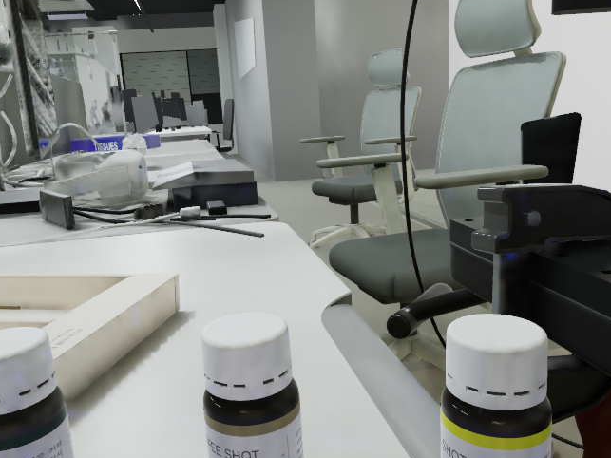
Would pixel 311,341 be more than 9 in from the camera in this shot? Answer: Yes
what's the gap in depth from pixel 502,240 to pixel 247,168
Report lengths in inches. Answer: Approx. 22.7 in
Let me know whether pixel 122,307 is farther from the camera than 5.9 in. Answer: Yes
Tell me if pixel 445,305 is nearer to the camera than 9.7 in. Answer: No
